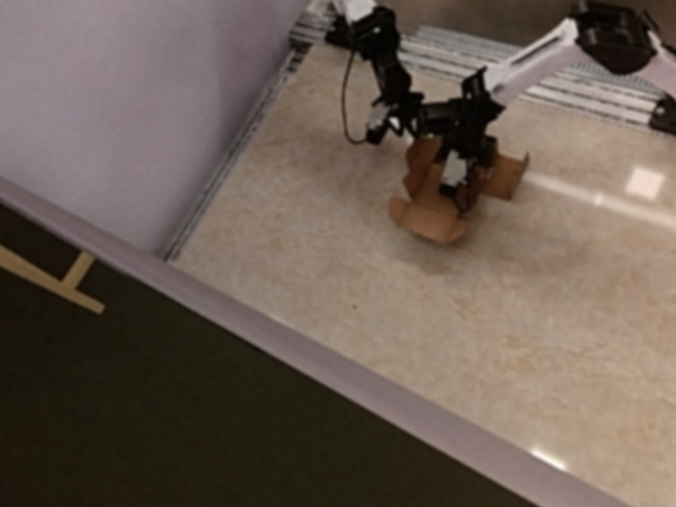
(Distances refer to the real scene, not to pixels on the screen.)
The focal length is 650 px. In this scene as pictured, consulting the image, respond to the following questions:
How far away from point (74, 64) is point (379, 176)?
26.85 inches

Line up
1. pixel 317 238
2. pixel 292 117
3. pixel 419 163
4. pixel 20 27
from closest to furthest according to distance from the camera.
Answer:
pixel 20 27, pixel 419 163, pixel 317 238, pixel 292 117

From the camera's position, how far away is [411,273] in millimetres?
1363

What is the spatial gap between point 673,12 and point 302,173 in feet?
2.929

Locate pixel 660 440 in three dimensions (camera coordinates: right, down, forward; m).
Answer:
(0.537, 0.309, 1.131)

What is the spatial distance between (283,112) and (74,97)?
54.9cm

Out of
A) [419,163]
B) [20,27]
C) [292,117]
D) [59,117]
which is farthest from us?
[292,117]

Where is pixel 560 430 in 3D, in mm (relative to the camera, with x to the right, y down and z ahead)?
(388, 308, 1179)

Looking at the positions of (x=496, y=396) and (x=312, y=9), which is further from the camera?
(x=312, y=9)

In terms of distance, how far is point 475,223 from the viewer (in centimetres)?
136.2

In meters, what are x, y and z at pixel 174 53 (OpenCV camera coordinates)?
(-0.361, -0.442, 1.389)

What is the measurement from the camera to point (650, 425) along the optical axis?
1.143 meters

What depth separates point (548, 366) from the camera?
1222mm

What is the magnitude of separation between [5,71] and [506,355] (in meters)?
1.036

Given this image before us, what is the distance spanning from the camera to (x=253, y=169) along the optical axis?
5.176ft

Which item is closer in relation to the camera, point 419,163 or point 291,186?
point 419,163

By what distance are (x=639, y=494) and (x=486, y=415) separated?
10.41 inches

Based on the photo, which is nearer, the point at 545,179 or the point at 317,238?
the point at 545,179

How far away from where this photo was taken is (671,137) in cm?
131.1

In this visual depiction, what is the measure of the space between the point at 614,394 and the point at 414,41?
0.923m

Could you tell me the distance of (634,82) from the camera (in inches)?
54.05

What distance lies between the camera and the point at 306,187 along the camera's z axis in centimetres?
151.4

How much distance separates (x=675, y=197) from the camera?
1267 mm
